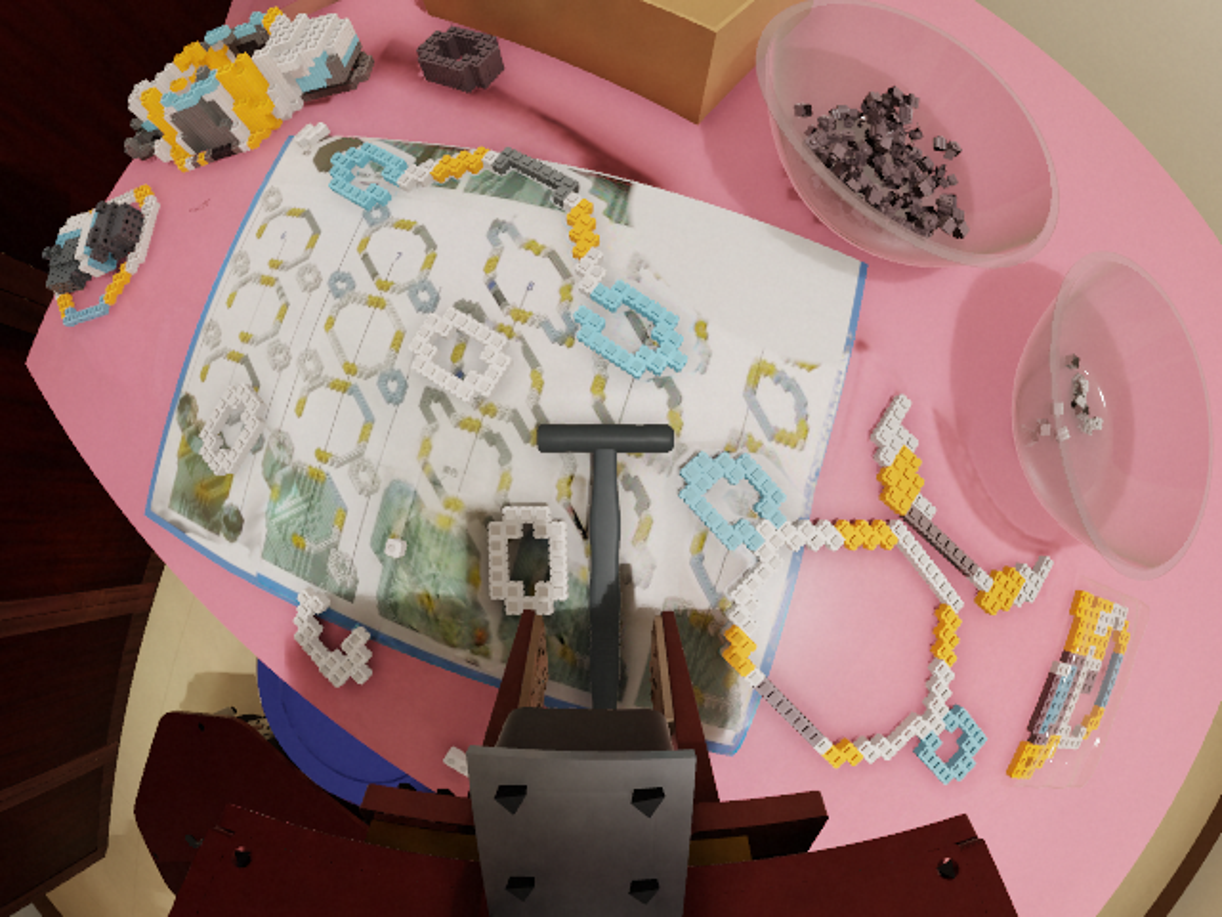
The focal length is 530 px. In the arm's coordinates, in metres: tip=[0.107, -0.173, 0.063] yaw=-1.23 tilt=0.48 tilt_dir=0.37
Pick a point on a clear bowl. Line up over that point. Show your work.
Clear bowl: pixel (1148, 472)
Where the gripper would land: (602, 616)
Error right in the image ≈ 0.275 m
Error up in the image ≈ 0.049 m
Image right, in the arm's axes = (cos(yaw), sin(yaw)) = (cos(-1.23), sin(-1.23)) = (0.334, -0.942)
Image up, in the arm's axes = (-sin(yaw), cos(yaw)) = (0.942, 0.334)
Move = error right · image right + error up · image up = 0.275 · (0.334, -0.942) + 0.049 · (0.942, 0.334) = (0.138, -0.243) m
Target = tip + move = (0.107, -0.173) + (0.138, -0.243) = (0.245, -0.416) m
Distance to move = √(0.138² + (-0.243)²) = 0.279 m
Lined up before moving (within 0.02 m)? 0.279 ≥ 0.02, so no
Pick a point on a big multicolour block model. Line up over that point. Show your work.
Big multicolour block model: pixel (268, 52)
Where the gripper would land: (602, 616)
Error right in the image ≈ -0.169 m
Error up in the image ≈ 0.257 m
Image right, in the arm's axes = (cos(yaw), sin(yaw)) = (cos(-1.23), sin(-1.23)) = (0.334, -0.942)
Image up, in the arm's axes = (-sin(yaw), cos(yaw)) = (0.942, 0.334)
Move = error right · image right + error up · image up = -0.169 · (0.334, -0.942) + 0.257 · (0.942, 0.334) = (0.186, 0.245) m
Target = tip + move = (0.107, -0.173) + (0.186, 0.245) = (0.293, 0.072) m
Distance to move = √(0.186² + 0.245²) = 0.308 m
Lined up before moving (within 0.02 m)? 0.308 ≥ 0.02, so no
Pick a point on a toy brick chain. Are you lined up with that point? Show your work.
Toy brick chain: pixel (455, 167)
Where the gripper would land: (602, 616)
Error right in the image ≈ -0.065 m
Error up in the image ≈ 0.184 m
Image right, in the arm's axes = (cos(yaw), sin(yaw)) = (cos(-1.23), sin(-1.23)) = (0.334, -0.942)
Image up, in the arm's axes = (-sin(yaw), cos(yaw)) = (0.942, 0.334)
Move = error right · image right + error up · image up = -0.065 · (0.334, -0.942) + 0.184 · (0.942, 0.334) = (0.152, 0.123) m
Target = tip + move = (0.107, -0.173) + (0.152, 0.123) = (0.259, -0.050) m
Distance to move = √(0.152² + 0.123²) = 0.196 m
Lined up (within 0.02 m)? 0.196 ≥ 0.02, so no
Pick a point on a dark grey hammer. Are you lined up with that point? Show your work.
Dark grey hammer: pixel (558, 438)
Where the gripper would land: (602, 616)
Error right in the image ≈ -0.016 m
Error up in the image ≈ 0.064 m
Image right, in the arm's axes = (cos(yaw), sin(yaw)) = (cos(-1.23), sin(-1.23)) = (0.334, -0.942)
Image up, in the arm's axes = (-sin(yaw), cos(yaw)) = (0.942, 0.334)
Move = error right · image right + error up · image up = -0.016 · (0.334, -0.942) + 0.064 · (0.942, 0.334) = (0.055, 0.036) m
Target = tip + move = (0.107, -0.173) + (0.055, 0.036) = (0.162, -0.137) m
Distance to move = √(0.055² + 0.036²) = 0.066 m
Lined up (within 0.02 m)? 0.066 ≥ 0.02, so no
